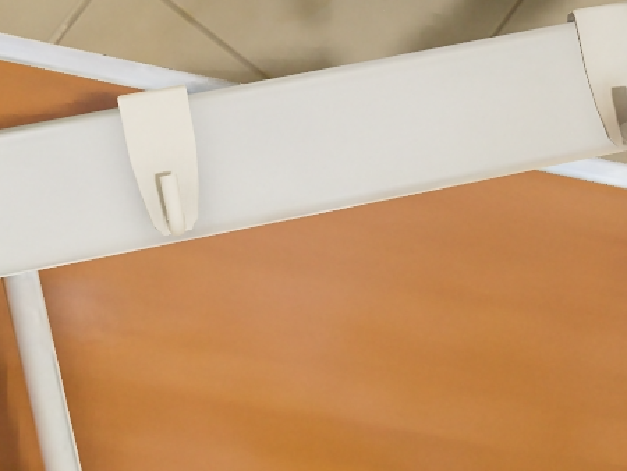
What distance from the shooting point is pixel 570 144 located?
266 millimetres

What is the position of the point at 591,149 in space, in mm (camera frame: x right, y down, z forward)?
(72, -22, 267)

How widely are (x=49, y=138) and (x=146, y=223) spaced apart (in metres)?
0.031

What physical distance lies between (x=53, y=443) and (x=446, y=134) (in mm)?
235

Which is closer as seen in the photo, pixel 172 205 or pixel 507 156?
pixel 172 205

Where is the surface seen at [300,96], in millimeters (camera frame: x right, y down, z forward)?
(-3, -34, 256)

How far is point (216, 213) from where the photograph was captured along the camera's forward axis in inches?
9.99

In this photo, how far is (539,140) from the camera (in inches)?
10.43

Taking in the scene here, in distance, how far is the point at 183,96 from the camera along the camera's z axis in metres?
0.249

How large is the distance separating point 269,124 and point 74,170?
49 mm

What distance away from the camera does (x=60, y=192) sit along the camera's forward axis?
9.77 inches

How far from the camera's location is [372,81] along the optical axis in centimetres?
25.8

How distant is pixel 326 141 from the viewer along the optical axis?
257 mm

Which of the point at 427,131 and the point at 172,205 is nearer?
the point at 172,205

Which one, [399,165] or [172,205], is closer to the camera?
[172,205]

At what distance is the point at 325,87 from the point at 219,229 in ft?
0.145

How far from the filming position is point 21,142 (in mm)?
246

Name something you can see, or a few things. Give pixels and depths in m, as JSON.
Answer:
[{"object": "white plastic clip", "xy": [610, 35], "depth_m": 0.266}]
